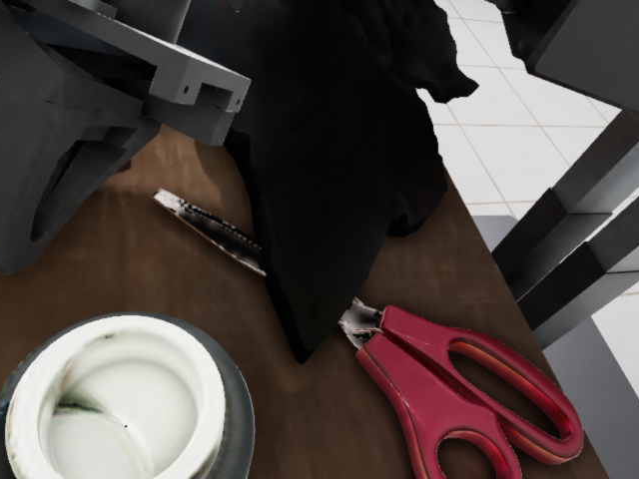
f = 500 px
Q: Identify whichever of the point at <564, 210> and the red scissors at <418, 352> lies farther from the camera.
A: The point at <564, 210>
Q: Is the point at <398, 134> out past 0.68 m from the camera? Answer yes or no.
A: No
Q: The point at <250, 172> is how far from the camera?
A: About 0.258 m
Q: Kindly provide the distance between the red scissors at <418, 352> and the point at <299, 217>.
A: About 0.083 m
